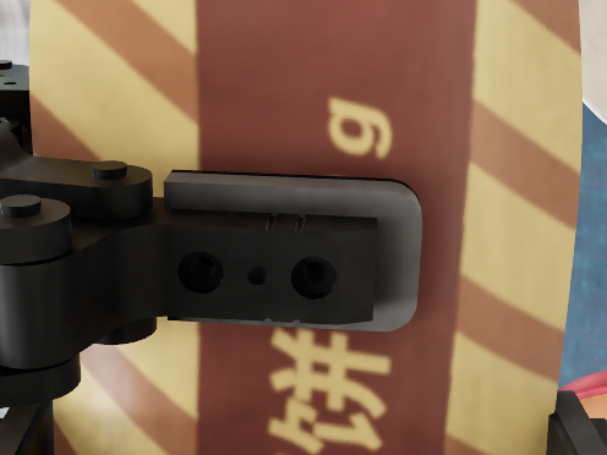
Q: What depth would a depth sensor at the camera report for the spot at pixel (530, 198) (meters)?
A: 0.146
Q: Need depth of the spot at pixel (364, 6) from the camera. Measure in meters.
A: 0.140
Q: Could you check if the spot at pixel (86, 51) is closer to the camera than 0.31 meters?
A: Yes.
Q: Tell me the distance from the viewpoint to the spot at pixel (253, 133). Measure in meters.
A: 0.142
Q: More than 0.2 meters between the camera and the spot at pixel (278, 120)?
A: No.
